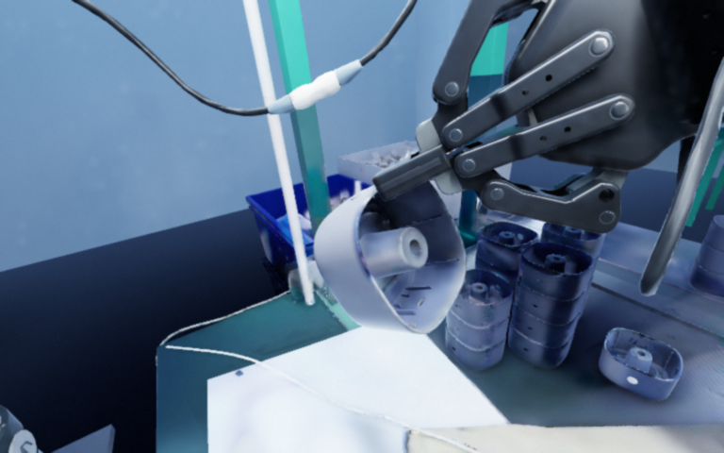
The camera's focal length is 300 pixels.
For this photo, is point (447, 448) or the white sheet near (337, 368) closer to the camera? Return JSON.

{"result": "point (447, 448)"}

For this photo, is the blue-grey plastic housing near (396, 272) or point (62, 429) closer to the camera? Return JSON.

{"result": "blue-grey plastic housing near (396, 272)"}

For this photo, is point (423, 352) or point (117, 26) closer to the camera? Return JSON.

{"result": "point (117, 26)"}

